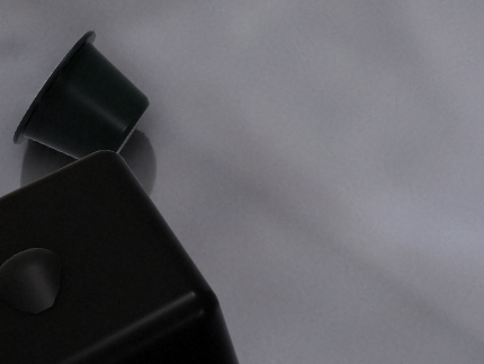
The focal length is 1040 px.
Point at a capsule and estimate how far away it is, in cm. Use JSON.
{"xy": [108, 99], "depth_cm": 28.7}
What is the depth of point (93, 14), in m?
0.332
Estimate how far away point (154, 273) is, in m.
0.143
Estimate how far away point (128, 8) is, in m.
0.334
